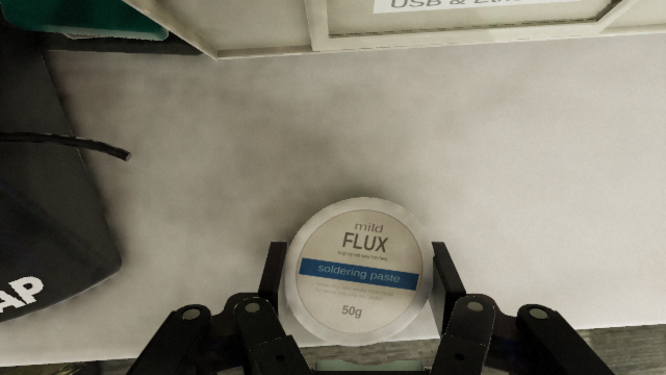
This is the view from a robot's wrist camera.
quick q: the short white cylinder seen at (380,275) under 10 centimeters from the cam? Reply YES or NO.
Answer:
NO
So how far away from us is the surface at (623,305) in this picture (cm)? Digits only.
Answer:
20.6
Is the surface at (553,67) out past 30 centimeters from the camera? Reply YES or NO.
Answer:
NO
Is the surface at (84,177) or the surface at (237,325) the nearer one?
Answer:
surface at (237,325)
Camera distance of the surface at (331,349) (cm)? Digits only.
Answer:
154.7
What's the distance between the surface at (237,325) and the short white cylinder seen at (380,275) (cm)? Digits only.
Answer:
5.8
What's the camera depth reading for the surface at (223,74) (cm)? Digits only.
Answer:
21.5
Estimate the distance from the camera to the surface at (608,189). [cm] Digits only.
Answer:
20.9
